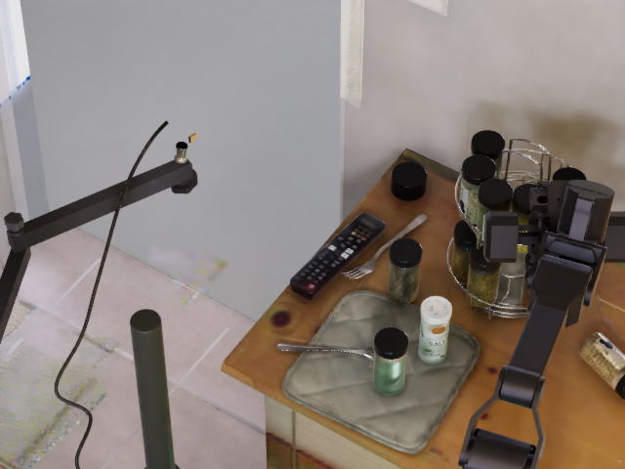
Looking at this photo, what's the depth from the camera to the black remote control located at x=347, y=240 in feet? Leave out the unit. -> 8.8
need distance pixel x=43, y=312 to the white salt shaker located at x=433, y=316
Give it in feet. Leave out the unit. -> 4.7
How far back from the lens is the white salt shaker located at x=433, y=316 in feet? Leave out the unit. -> 8.1
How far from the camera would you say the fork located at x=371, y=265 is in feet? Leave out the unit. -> 8.7
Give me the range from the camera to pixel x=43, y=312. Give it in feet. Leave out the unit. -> 12.3
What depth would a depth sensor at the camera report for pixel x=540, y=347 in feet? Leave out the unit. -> 6.9
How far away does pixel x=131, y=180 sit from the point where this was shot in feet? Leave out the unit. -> 7.6
